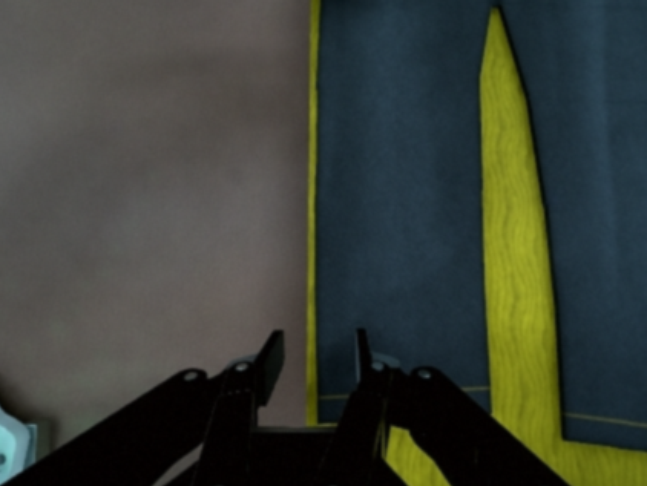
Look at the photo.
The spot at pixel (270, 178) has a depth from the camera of 283 millimeters.
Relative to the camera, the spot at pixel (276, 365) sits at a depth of 141 millimeters.
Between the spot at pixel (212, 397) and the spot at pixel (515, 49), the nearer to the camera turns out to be the spot at pixel (212, 397).
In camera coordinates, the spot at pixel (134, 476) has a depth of 88 millimeters.
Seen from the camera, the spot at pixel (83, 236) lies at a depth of 290 millimeters.
